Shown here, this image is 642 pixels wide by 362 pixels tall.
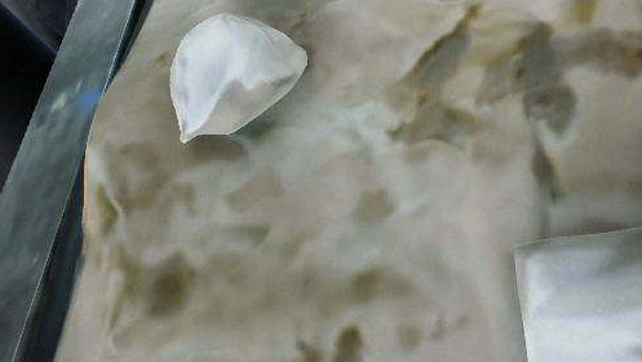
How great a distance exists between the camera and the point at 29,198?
27.9 cm

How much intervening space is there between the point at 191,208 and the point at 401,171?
7.4 cm

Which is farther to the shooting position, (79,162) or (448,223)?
(79,162)

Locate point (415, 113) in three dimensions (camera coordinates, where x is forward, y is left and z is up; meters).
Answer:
(0.213, -0.031, 0.022)

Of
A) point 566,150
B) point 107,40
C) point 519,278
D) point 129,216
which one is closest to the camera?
point 519,278

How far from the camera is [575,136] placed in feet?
0.589

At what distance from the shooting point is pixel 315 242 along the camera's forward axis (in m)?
0.200

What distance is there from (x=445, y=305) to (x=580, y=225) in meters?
0.039

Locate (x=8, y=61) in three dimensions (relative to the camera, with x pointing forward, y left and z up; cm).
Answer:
(45.9, 22.7, 8.7)

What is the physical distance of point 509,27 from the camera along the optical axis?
0.693 feet

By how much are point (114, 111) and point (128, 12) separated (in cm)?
9.4

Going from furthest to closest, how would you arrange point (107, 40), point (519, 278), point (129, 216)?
point (107, 40) → point (129, 216) → point (519, 278)

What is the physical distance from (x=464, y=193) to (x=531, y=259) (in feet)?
0.125

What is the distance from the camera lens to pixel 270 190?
0.722ft

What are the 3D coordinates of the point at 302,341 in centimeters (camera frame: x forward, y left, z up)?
(18.1, 0.5, -4.5)

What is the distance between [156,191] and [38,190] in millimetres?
83

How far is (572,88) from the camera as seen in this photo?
18.9cm

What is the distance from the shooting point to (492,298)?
0.165 meters

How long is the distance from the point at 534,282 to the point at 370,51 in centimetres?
11.5

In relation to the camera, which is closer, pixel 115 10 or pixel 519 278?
pixel 519 278

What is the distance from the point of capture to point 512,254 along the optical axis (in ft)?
0.553

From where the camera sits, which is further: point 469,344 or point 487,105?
point 487,105

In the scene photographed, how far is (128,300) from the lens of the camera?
0.685ft
